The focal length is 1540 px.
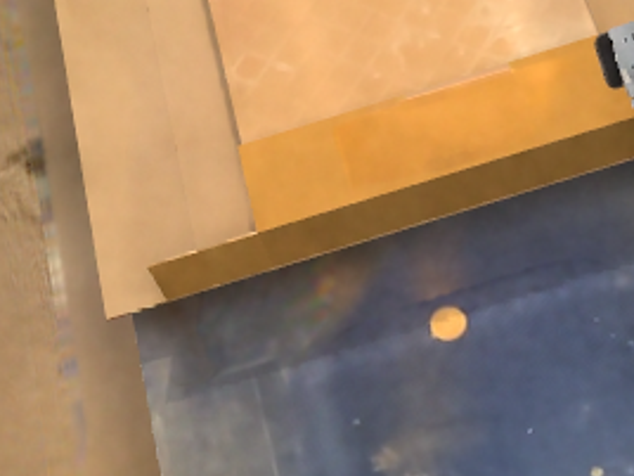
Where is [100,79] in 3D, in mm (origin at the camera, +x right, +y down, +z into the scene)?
(-195, -143, 1400)

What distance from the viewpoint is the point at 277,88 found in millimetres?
1291

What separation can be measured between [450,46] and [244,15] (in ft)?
0.616

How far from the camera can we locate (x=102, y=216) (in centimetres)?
132.4

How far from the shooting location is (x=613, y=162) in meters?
1.237

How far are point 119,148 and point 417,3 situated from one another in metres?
0.289

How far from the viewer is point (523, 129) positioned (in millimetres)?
1214

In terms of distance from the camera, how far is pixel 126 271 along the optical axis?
129.1 centimetres

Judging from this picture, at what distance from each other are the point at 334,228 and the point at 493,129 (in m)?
0.149

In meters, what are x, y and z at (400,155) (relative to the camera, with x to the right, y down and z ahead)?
(0.067, -0.066, 1.227)

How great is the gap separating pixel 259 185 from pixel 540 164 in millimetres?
226

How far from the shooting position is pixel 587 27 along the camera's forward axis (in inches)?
49.32

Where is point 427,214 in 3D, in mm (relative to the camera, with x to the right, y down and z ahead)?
(89, -19, 1244)

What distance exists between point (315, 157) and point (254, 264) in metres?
0.100

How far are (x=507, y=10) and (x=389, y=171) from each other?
179mm

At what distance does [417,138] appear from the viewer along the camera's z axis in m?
1.232

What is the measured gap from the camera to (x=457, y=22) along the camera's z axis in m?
1.284

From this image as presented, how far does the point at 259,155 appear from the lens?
1.258 m
